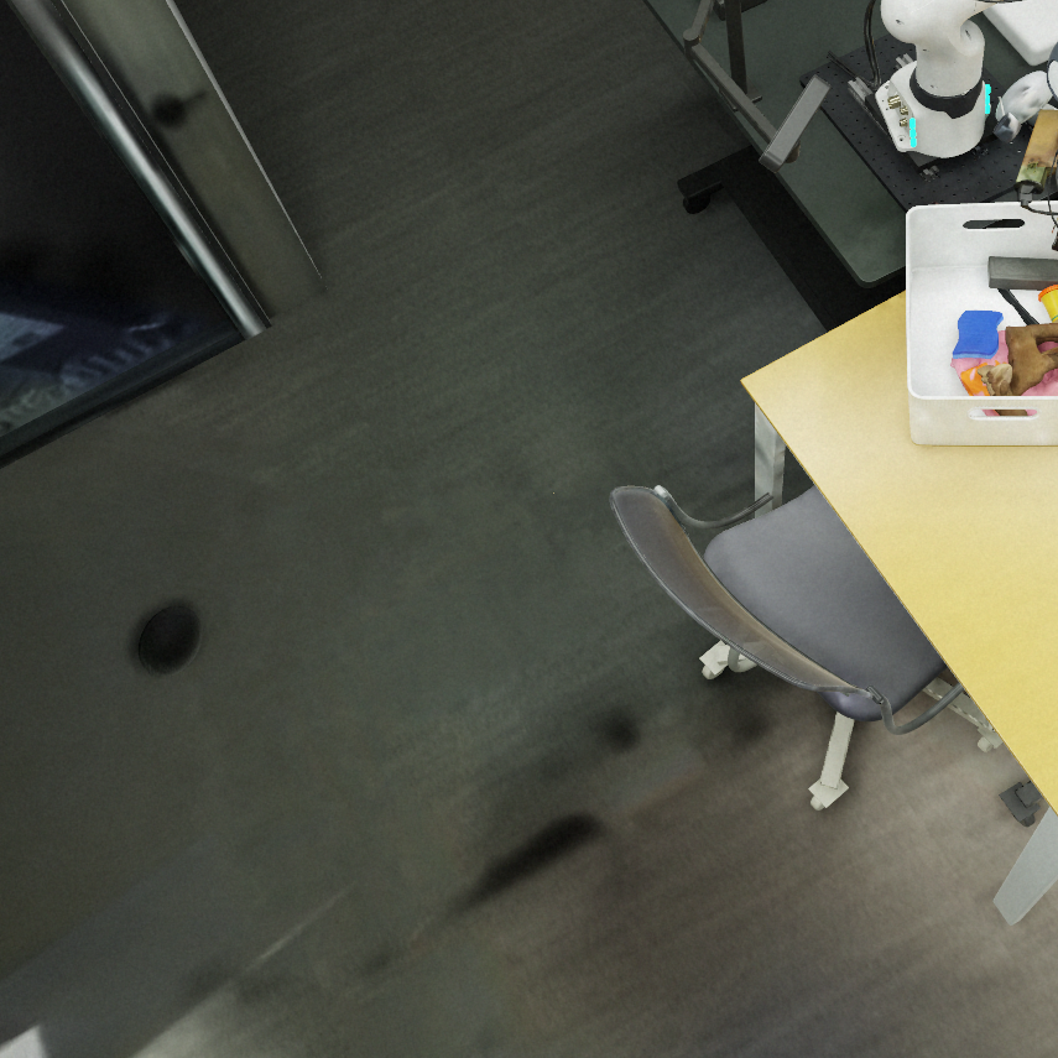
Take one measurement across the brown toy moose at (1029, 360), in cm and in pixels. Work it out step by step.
Real size: about 10.7 cm
Opposite edges: (1029, 325), (1029, 388)
Size in pixels = 388 - 325 = 63 px
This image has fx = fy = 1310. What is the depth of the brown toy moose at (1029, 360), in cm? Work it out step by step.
Depth = focal length * real size / size in pixels = 1310 * 10.7 / 63 = 222.5 cm
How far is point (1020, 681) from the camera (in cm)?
194.2
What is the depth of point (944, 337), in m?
2.242
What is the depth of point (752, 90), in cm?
261.9
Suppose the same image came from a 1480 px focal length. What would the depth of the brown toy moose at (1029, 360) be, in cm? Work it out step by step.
Depth = focal length * real size / size in pixels = 1480 * 10.7 / 63 = 251.4 cm
